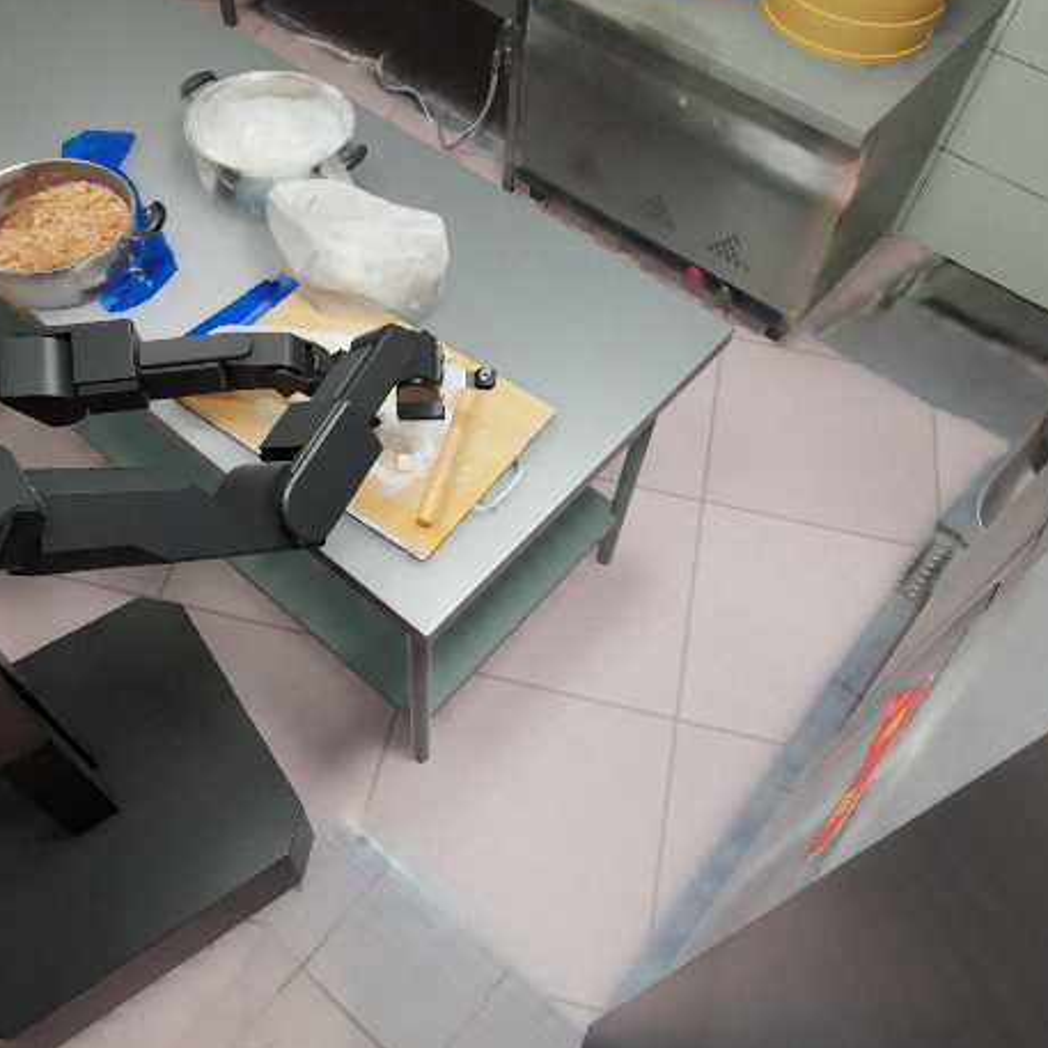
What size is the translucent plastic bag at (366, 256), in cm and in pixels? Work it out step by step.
Actual size ≈ 30.5 cm
Opposite edges: (268, 196), (438, 300)
Size in pixels = √((438 − 268)² + (300 − 196)²) = 199 px
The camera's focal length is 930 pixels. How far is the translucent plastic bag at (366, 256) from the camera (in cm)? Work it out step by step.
Depth = focal length × actual size / size in pixels = 930 × 30.5 / 199 = 142.5 cm
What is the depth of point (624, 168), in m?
2.584
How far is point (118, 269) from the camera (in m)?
1.541
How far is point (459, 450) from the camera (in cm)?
140.3
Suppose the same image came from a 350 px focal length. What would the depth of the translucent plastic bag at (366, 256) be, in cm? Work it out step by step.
Depth = focal length × actual size / size in pixels = 350 × 30.5 / 199 = 53.6 cm
